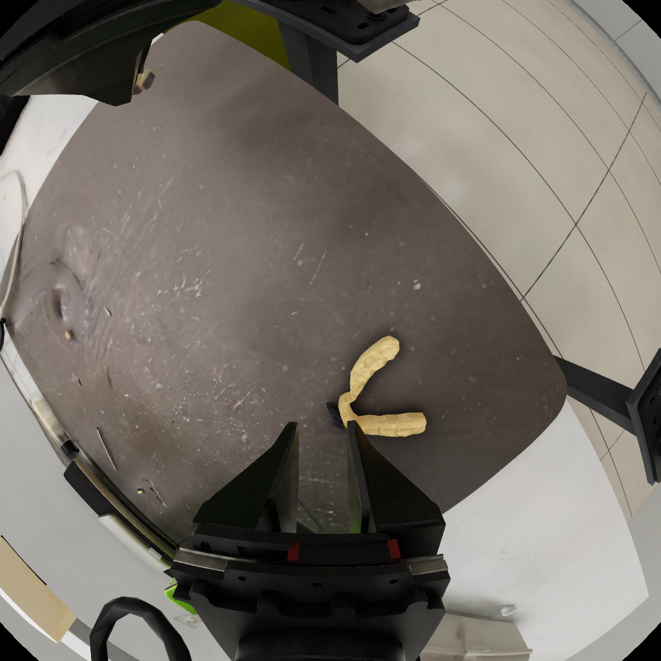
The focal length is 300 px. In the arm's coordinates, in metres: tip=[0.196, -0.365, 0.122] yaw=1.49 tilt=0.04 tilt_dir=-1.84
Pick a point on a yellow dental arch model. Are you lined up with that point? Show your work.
Yellow dental arch model: at (374, 363)
Where the gripper would land: (328, 408)
Error right in the image ~ 0.028 m
Error up in the image ~ 0.034 m
Image right, in the arm's axes = (cos(yaw), sin(yaw)) = (cos(1.49), sin(1.49)) = (0.081, 0.997)
Image up, in the arm's axes = (-sin(yaw), cos(yaw)) = (-0.997, 0.081)
Move = error right * image right + error up * image up = 0.028 * (0.081, 0.997) + 0.034 * (-0.997, 0.081) = (-0.032, 0.031) m
New position = tip + move = (0.196, -0.365) + (-0.032, 0.031) = (0.164, -0.334) m
Distance to move = sqrt((-0.032)**2 + 0.031**2) = 0.045 m
Lined up (within 0.02 m)? 0.045 >= 0.02, so no
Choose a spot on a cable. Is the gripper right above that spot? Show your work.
Cable: at (4, 301)
Where the gripper would land: (328, 408)
Error right in the image ~ -0.355 m
Error up in the image ~ 0.083 m
Image right, in the arm's axes = (cos(yaw), sin(yaw)) = (cos(1.49), sin(1.49)) = (0.081, 0.997)
Image up, in the arm's axes = (-sin(yaw), cos(yaw)) = (-0.997, 0.081)
Move = error right * image right + error up * image up = -0.355 * (0.081, 0.997) + 0.083 * (-0.997, 0.081) = (-0.112, -0.347) m
New position = tip + move = (0.196, -0.365) + (-0.112, -0.347) = (0.084, -0.712) m
Distance to move = sqrt((-0.112)**2 + (-0.347)**2) = 0.365 m
Lined up (within 0.02 m)? 0.365 >= 0.02, so no
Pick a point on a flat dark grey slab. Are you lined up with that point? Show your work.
Flat dark grey slab: at (149, 545)
Where the gripper would land: (328, 408)
Error right in the image ~ -0.185 m
Error up in the image ~ -0.171 m
Image right, in the arm's axes = (cos(yaw), sin(yaw)) = (cos(1.49), sin(1.49)) = (0.081, 0.997)
Image up, in the arm's axes = (-sin(yaw), cos(yaw)) = (-0.997, 0.081)
Move = error right * image right + error up * image up = -0.185 * (0.081, 0.997) + (-0.171) * (-0.997, 0.081) = (0.156, -0.198) m
New position = tip + move = (0.196, -0.365) + (0.156, -0.198) = (0.352, -0.563) m
Distance to move = sqrt(0.156**2 + (-0.198)**2) = 0.252 m
Lined up (within 0.02 m)? 0.252 >= 0.02, so no
